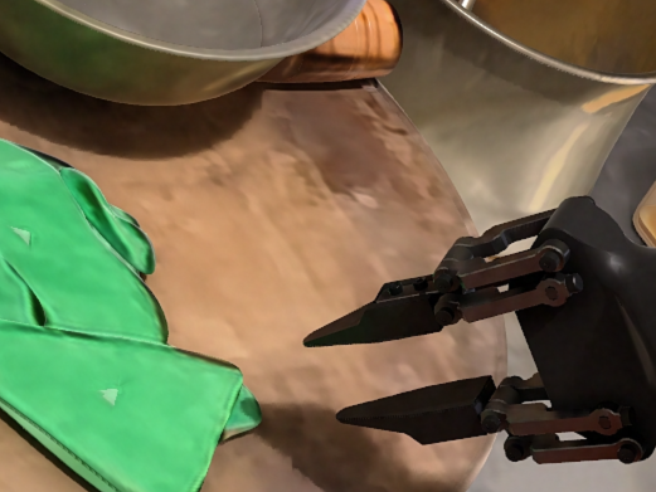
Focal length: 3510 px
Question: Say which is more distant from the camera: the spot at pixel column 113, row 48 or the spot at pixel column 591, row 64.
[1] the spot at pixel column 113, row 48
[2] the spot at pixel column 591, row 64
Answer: [2]

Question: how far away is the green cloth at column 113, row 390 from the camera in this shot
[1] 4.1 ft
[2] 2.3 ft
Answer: [1]

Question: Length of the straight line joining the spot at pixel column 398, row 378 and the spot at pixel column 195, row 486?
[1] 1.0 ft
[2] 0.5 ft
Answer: [2]

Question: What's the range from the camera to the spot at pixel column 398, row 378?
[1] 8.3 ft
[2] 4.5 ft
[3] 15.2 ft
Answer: [2]

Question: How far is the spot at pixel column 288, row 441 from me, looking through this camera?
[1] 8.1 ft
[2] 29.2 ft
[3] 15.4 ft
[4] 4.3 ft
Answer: [4]

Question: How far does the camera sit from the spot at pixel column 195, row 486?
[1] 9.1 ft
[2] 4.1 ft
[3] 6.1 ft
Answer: [2]

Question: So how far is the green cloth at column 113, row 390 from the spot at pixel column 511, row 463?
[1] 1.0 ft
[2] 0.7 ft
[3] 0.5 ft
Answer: [1]

